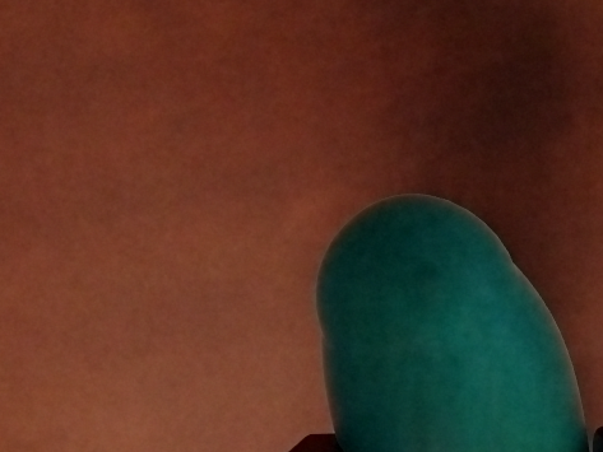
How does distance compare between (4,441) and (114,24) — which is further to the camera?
(4,441)

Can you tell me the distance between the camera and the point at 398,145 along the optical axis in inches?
4.85

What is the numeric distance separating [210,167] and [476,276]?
0.160ft

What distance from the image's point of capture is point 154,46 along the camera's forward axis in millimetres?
124

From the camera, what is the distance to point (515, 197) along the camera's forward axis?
4.85 inches

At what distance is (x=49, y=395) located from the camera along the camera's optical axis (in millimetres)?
151

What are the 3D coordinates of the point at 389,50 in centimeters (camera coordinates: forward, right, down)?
(11.8, 1.0, -1.9)

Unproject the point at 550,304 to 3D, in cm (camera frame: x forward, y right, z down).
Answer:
(12.9, 3.0, 1.0)

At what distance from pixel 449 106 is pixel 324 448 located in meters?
0.04

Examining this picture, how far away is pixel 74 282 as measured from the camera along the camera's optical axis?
0.14m

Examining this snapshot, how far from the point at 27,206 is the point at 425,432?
0.219 ft

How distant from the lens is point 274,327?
5.45 inches

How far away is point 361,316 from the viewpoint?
0.299 feet

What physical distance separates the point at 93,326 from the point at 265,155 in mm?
36

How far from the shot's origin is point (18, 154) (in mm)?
134

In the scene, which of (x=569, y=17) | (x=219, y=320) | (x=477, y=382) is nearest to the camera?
(x=477, y=382)

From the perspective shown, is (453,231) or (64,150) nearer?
(453,231)
